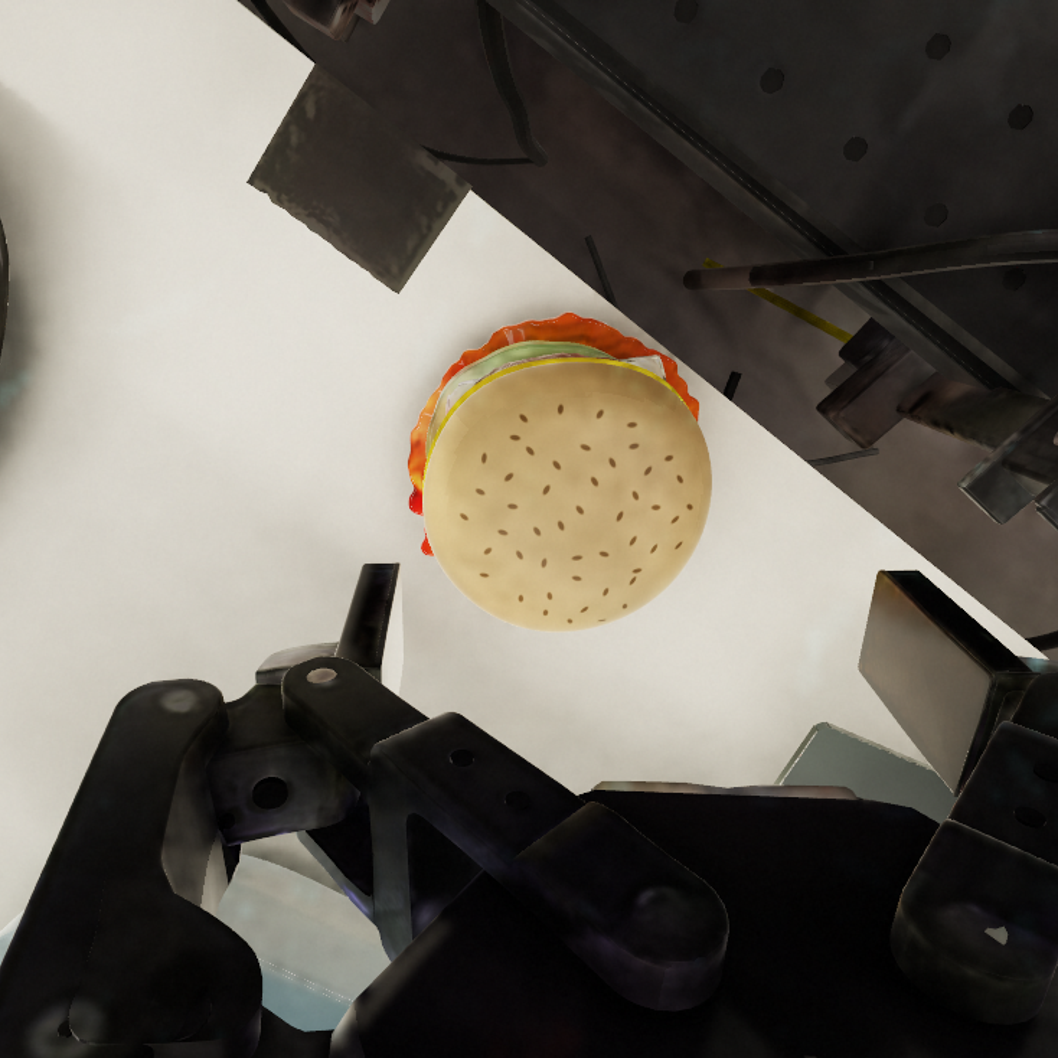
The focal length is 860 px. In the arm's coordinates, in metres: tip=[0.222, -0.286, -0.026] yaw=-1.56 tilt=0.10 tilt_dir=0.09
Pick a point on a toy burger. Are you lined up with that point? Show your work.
Toy burger: at (542, 482)
Spot straight below the gripper: (603, 552)
Offset right in the image: about -0.014 m
Offset up in the image: about 0.016 m
Image right, in the arm's axes = (cos(yaw), sin(yaw)) = (cos(-1.56), sin(-1.56)) = (0.011, -1.000)
Image up, in the arm's axes = (-sin(yaw), cos(yaw)) = (1.000, 0.011)
Move = offset right * image right + offset up * image up = -0.014 * (0.011, -1.000) + 0.016 * (1.000, 0.011) = (0.016, 0.014) m
Goal = tip + move = (0.222, -0.286) + (0.016, 0.014) = (0.238, -0.272) m
Distance to move = sqrt(0.016^2 + 0.014^2) = 0.021 m
Lined up (within 0.02 m)? 0.021 >= 0.02, so no
